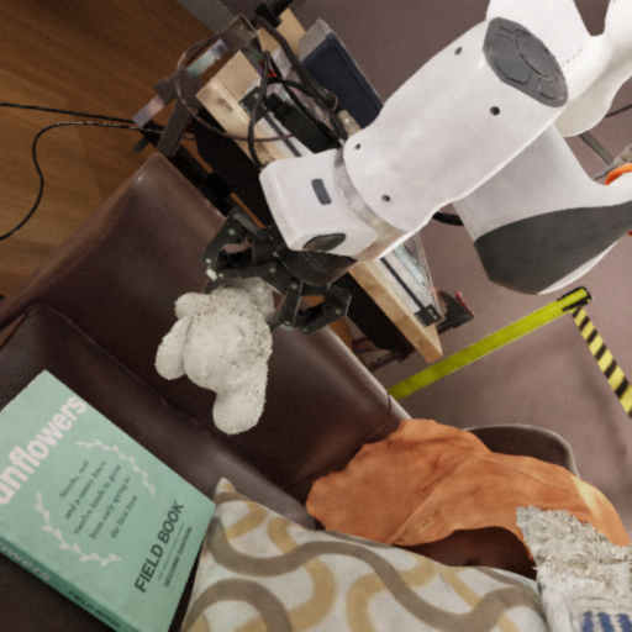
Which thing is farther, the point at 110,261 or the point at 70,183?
the point at 70,183

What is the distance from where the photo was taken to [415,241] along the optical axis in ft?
3.819

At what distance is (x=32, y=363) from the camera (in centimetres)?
59.2

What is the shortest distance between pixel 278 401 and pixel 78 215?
103.0 cm

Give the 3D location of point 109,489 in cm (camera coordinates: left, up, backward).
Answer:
(20.4, -17.1, -52.8)

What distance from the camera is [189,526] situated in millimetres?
571

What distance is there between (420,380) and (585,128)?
1.564 m

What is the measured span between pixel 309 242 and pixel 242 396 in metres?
0.152

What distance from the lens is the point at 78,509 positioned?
1.618 feet

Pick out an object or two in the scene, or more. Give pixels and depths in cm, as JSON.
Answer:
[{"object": "white stuffed toy", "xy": [228, 327], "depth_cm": 43.5}, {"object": "green book", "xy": [82, 483], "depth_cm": 51.1}]

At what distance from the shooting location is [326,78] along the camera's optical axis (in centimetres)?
101.6

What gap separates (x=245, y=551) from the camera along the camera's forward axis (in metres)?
0.542

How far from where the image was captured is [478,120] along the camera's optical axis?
0.320 metres

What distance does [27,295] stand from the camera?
700mm

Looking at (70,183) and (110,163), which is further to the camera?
(110,163)

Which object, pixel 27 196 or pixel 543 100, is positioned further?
pixel 27 196

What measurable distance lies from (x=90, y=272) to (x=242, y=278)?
10.65 inches

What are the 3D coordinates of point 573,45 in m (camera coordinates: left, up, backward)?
(-0.358, 0.377, -0.745)
